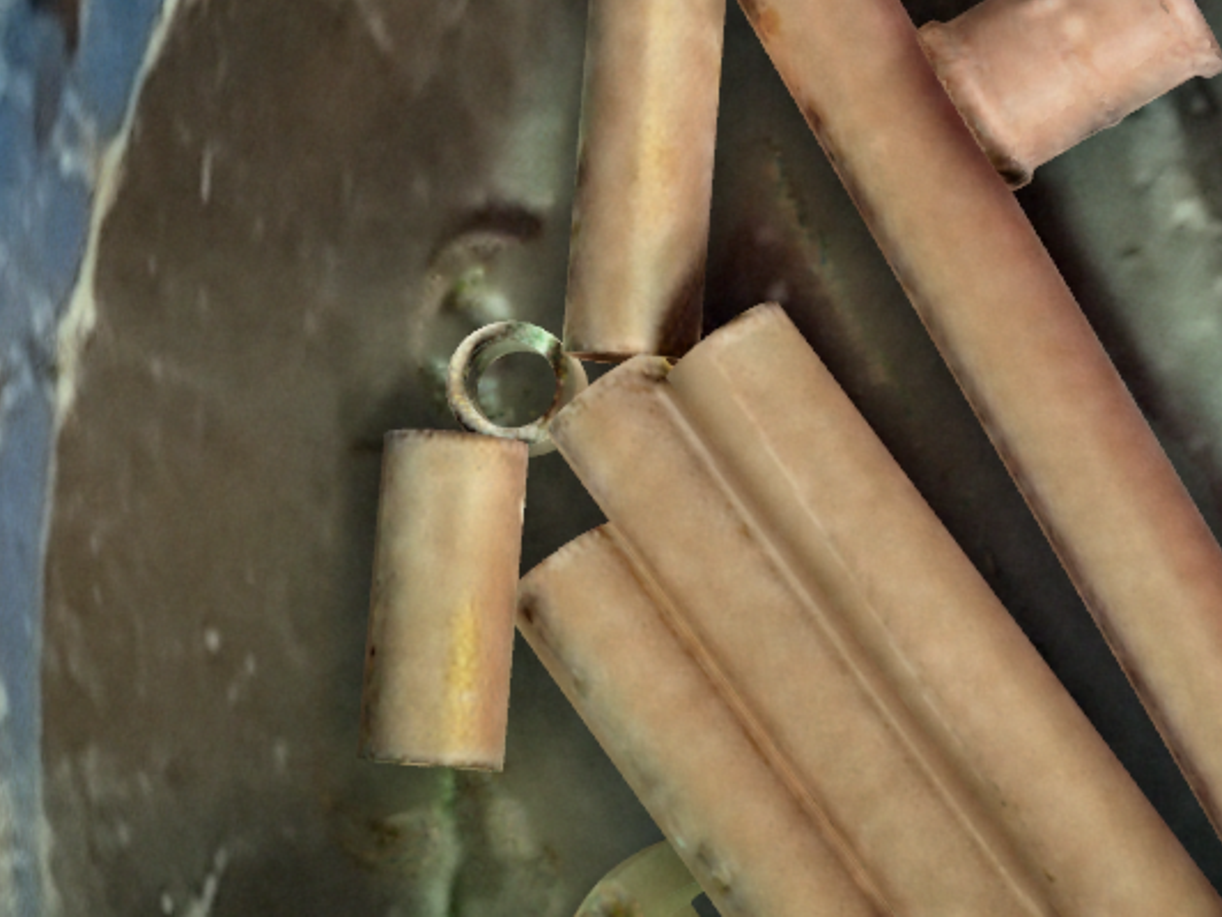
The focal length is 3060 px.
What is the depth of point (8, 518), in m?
0.330
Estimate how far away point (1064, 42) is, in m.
0.405
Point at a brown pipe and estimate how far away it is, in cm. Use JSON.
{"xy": [887, 798], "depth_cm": 40.8}
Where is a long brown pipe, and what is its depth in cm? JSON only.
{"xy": [1062, 458], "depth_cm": 40.6}
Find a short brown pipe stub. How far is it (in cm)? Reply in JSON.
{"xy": [444, 596], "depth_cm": 41.2}
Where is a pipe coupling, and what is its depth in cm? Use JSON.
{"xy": [1039, 60], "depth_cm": 40.6}
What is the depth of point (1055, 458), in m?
0.407
